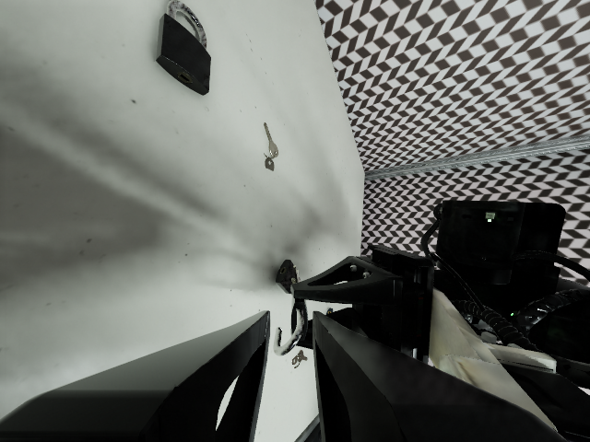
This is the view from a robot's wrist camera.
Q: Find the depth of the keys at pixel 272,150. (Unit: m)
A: 0.209m
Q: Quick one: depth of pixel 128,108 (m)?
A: 0.101m
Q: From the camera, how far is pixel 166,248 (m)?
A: 0.114m
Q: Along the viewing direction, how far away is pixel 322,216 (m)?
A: 0.338m
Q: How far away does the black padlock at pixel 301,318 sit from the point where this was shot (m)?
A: 0.119m
